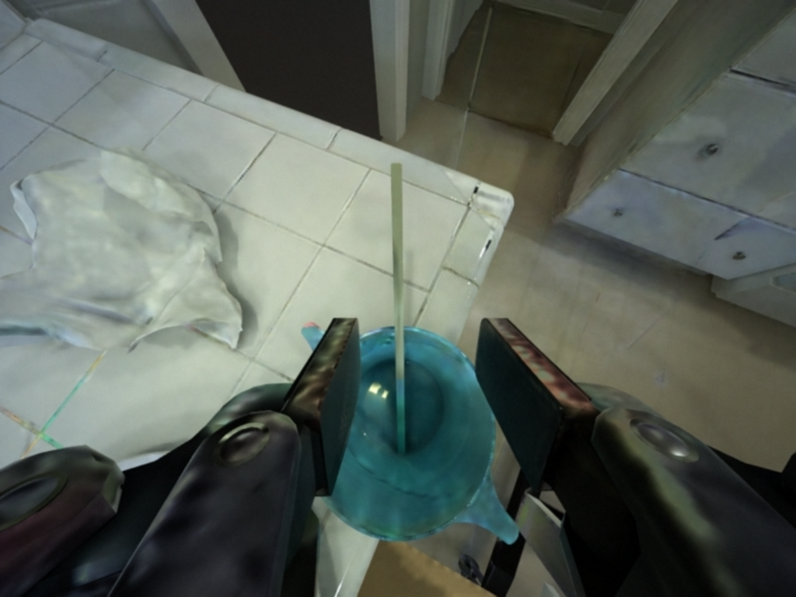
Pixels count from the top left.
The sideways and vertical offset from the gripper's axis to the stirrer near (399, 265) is 7 mm left and 16 mm up.
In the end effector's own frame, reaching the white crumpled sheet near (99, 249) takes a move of 222 mm left, 14 mm up and 106 mm forward.
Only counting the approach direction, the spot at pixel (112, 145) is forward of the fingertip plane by 220 mm.
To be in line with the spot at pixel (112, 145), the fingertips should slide 303 mm left.
